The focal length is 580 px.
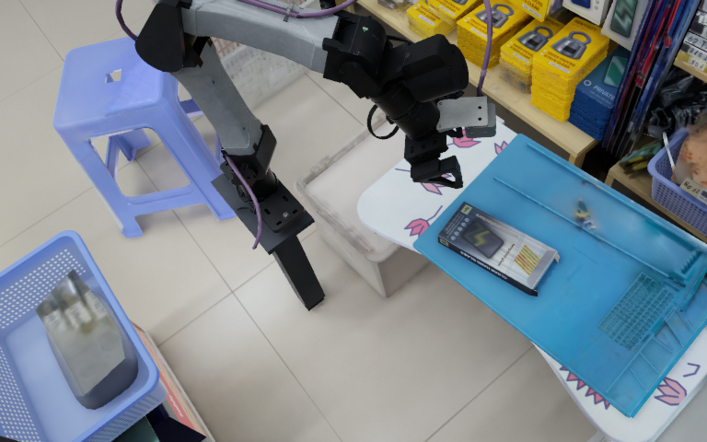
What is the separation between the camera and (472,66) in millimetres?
1614

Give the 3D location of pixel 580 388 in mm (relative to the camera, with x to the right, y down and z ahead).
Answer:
(332, 245, 845)

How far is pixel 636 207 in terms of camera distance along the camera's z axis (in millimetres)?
978

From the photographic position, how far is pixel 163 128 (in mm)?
1367

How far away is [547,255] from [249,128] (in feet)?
1.694

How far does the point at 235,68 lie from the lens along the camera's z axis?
170.5 centimetres

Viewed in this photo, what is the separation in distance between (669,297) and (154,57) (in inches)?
32.58

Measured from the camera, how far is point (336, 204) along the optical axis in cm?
136.3

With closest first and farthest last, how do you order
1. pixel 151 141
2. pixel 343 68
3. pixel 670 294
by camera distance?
1. pixel 343 68
2. pixel 670 294
3. pixel 151 141

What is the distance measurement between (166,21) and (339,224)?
69.6 centimetres

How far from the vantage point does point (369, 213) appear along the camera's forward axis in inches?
41.38

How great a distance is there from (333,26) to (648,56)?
0.765 metres

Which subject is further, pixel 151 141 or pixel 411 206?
pixel 151 141

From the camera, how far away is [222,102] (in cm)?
83.8

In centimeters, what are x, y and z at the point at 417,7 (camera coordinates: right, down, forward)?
(18.6, -61.9, 167.8)

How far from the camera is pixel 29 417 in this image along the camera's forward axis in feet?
3.325
